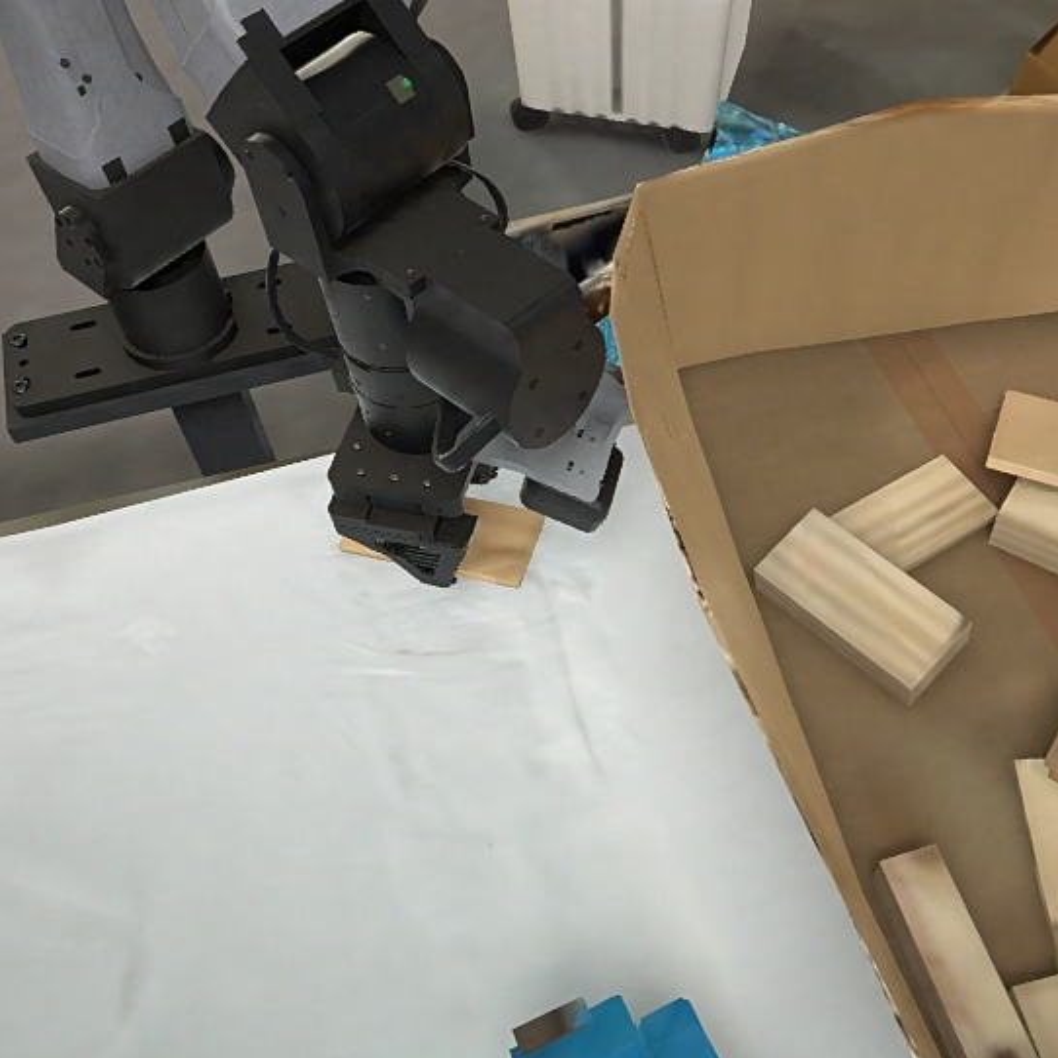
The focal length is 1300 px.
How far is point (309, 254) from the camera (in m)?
0.49
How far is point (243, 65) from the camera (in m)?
0.45
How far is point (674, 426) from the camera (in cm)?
62.7
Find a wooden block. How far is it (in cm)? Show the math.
Position in the image: (976, 990)
Opposite edges: (919, 988), (989, 957)
Apparent size = √((989 − 919)² + (988 − 957)²) = 77 px
True size ≈ 3.2 cm
Depth = focal length × true size ÷ apparent size = 1300 × 3.2 ÷ 77 = 54.0 cm
